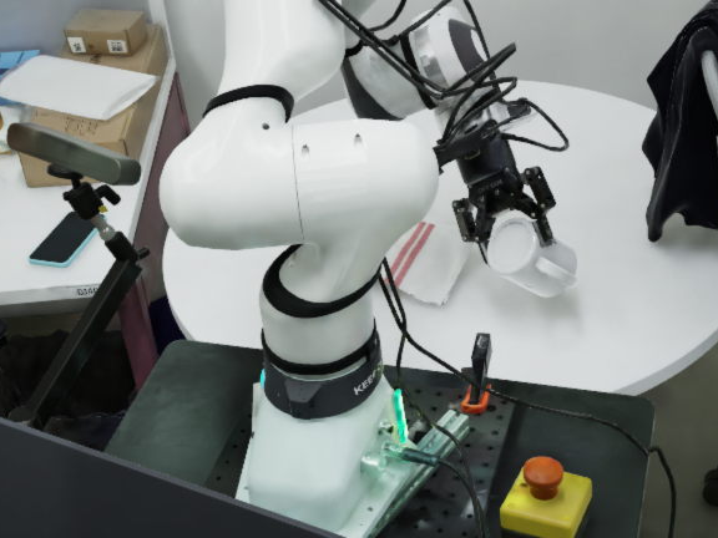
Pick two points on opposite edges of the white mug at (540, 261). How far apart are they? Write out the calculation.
Physical span ≈ 13.2 cm
Edge pixels: (491, 235), (577, 281)
Span in pixels = √((577 - 491)² + (281 - 235)²) = 98 px
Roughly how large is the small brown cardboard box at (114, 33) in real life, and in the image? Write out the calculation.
Physical span ≈ 15.4 cm
Edge pixels: (63, 30), (148, 35)
Span in pixels = √((148 - 63)² + (35 - 30)²) = 85 px
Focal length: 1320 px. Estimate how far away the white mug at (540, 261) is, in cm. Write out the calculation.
Depth = focal length · physical span / span in pixels = 1320 · 13.2 / 98 = 177.8 cm
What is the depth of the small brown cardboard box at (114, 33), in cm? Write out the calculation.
Depth = focal length · physical span / span in pixels = 1320 · 15.4 / 85 = 239.2 cm
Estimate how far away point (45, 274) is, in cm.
202.4
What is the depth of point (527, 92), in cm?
234.0
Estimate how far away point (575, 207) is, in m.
2.035
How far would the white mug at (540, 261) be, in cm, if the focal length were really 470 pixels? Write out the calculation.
Depth = focal length · physical span / span in pixels = 470 · 13.2 / 98 = 63.3 cm
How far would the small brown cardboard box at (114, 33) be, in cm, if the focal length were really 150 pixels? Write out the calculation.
Depth = focal length · physical span / span in pixels = 150 · 15.4 / 85 = 27.2 cm
